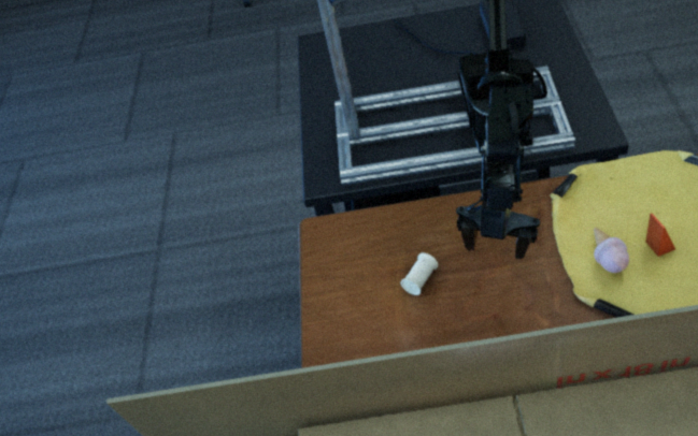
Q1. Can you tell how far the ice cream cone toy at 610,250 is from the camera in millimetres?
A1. 964mm

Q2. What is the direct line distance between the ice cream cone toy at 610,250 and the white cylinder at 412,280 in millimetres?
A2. 253mm

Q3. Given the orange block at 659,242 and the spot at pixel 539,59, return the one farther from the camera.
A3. The spot at pixel 539,59

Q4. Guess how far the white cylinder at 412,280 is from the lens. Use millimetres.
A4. 1002mm

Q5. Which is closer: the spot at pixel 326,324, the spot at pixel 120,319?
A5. The spot at pixel 326,324

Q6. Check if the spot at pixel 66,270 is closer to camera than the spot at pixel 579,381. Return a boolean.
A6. False

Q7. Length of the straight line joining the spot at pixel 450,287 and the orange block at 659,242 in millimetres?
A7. 273mm

